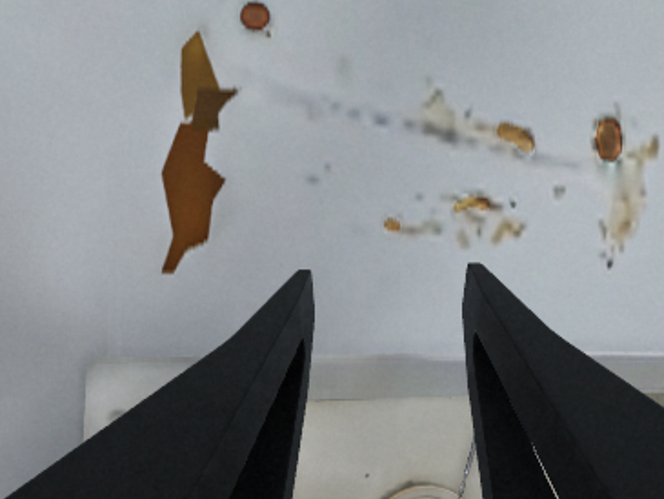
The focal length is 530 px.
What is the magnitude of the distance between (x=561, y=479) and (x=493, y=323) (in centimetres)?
3.0

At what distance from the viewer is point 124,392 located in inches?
10.82

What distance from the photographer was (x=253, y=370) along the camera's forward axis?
76 mm

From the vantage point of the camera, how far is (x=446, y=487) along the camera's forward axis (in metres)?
0.47

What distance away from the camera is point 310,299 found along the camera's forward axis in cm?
11.5

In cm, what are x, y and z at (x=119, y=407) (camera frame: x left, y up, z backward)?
(10.1, -7.5, -27.5)

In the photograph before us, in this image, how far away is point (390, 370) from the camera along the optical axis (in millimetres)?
284

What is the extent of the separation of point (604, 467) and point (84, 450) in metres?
0.05

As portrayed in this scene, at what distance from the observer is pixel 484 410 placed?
9.8cm

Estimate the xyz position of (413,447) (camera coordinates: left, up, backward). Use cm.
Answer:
(-7.2, -16.6, -46.2)

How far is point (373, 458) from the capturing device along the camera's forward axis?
0.46 m

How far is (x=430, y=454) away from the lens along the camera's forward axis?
0.46m

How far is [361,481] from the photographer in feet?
1.51

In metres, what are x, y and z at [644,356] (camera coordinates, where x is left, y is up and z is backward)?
(-0.179, -0.060, -0.294)

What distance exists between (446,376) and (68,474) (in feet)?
0.82

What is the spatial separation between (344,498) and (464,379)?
227mm

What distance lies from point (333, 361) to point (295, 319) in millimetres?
189

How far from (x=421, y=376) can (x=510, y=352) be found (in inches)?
8.48
